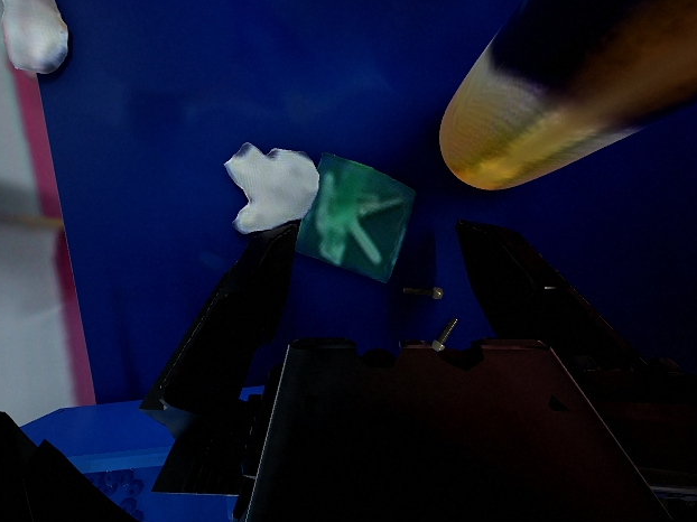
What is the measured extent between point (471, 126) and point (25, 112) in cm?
30.8

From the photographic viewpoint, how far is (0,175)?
14.4 cm

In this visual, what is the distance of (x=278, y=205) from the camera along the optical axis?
11.3 cm

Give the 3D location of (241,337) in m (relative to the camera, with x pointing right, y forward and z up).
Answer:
(-0.033, 0.068, -0.023)

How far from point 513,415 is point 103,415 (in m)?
0.186

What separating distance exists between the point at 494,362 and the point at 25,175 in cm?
29.3

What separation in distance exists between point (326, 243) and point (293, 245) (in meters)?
0.023

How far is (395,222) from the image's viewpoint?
0.392ft

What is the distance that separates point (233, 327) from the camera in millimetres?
63

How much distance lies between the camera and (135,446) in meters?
0.090

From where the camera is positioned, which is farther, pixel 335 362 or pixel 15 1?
pixel 15 1

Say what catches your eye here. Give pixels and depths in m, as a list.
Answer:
- green small packet [347,231]: 0.120 m
- white tissue [280,197]: 0.113 m

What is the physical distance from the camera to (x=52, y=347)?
15.5 centimetres

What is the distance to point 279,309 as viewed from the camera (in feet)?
0.276

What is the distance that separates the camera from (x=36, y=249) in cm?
15.5

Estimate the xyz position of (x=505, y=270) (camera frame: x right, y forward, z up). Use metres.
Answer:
(0.049, 0.071, -0.003)

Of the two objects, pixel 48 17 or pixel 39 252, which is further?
pixel 39 252
